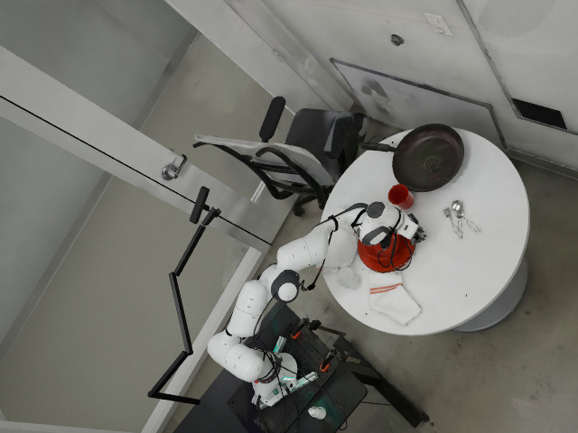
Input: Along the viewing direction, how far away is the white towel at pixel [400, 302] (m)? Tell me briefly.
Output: 2.43 m, roughly.
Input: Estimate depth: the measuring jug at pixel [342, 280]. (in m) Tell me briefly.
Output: Somewhere near 2.59 m.
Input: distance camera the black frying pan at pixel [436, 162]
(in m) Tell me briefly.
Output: Maybe 2.58 m.
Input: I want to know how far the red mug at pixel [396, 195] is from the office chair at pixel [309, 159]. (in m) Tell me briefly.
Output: About 0.50 m, straight-line.
